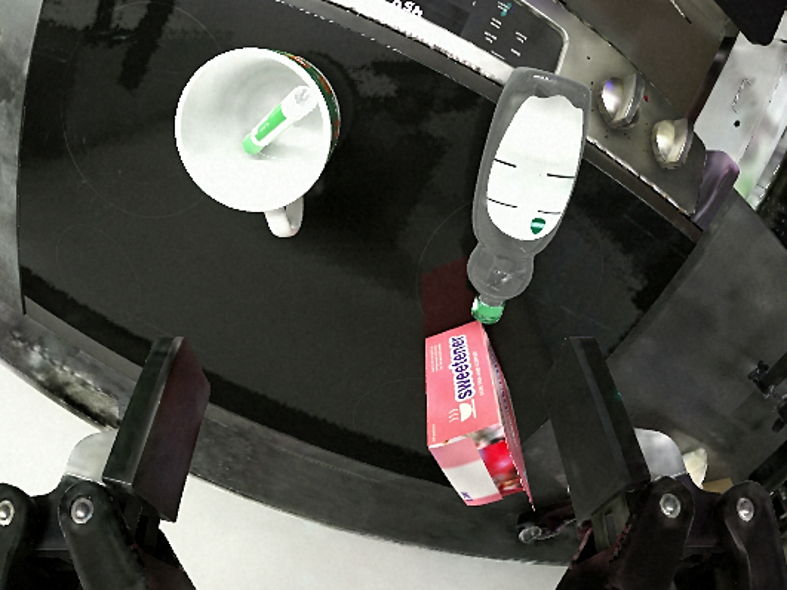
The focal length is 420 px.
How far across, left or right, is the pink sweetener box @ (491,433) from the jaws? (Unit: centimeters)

Right: 9.8 centimetres.

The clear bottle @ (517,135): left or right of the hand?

Right.

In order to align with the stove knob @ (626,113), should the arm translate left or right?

Right.

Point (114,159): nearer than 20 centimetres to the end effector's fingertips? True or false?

False.

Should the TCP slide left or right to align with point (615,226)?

Right.

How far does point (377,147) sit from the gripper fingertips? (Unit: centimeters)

~28.6 centimetres.

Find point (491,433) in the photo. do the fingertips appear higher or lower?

Higher.

